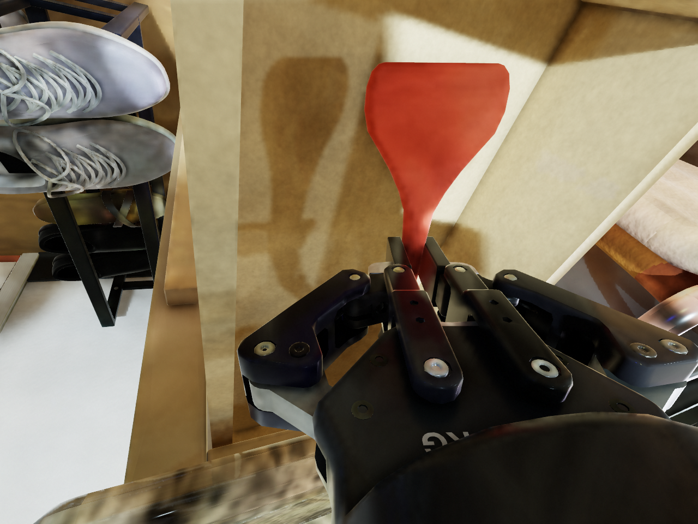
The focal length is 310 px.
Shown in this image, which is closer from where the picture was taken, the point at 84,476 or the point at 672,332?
the point at 672,332

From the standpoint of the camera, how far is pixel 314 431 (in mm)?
68

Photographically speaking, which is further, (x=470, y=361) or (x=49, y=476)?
(x=49, y=476)

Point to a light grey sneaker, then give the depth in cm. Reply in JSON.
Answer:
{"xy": [85, 71], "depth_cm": 37.5}

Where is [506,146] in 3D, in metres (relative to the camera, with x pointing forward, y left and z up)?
(0.186, -0.096, 0.070)

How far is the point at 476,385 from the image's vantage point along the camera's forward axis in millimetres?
77

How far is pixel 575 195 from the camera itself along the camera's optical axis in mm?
152

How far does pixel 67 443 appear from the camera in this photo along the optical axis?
0.604 meters

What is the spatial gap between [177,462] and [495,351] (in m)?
0.178

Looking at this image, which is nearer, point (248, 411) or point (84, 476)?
point (248, 411)

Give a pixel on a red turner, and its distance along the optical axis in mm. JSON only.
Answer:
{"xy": [420, 144], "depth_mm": 126}

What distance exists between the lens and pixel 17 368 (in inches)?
26.62

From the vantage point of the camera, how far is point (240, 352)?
83 millimetres

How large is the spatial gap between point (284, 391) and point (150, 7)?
2.837ft

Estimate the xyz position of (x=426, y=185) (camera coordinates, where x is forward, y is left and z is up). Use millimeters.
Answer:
(136, -34, 34)

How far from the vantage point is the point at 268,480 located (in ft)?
0.433

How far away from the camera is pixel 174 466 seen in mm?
165

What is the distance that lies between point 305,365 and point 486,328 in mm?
53

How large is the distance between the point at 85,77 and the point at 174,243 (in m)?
0.301
